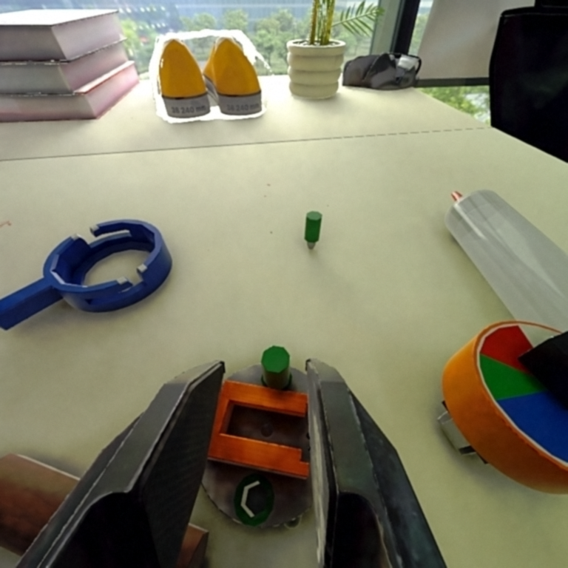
At what distance from the camera does the plug at x=271, y=359 appear? Round it. Say it as you would aloud. -> Ten centimetres.
Range to the orange shoes at x=180, y=72? Round it. Say it as you would aloud. -> Thirty-five centimetres.
Find the distance between the green potted plant at x=310, y=65 and the camera. Round it. Say it as you would aloud. -> Forty-three centimetres.
Which one is deeper in the image, the surface at x=341, y=51 or the surface at x=4, y=393? -> The surface at x=341, y=51.
Measure how far the plug at x=271, y=359 and the orange shoes at x=180, y=72 are from each other. Round it. Say it as you would aloud. -> Forty-three centimetres.
Can you tell me which is farther away, the blue collar at x=63, y=264 or the surface at x=404, y=401? -> The blue collar at x=63, y=264.
Ranking the surface at x=233, y=554 and the surface at x=252, y=290 by distance from the camera, which comes out farther? -> The surface at x=252, y=290.
Depth of the surface at x=46, y=475 from the viewer? Round it. Say it as you would aloud. -> Nine centimetres.
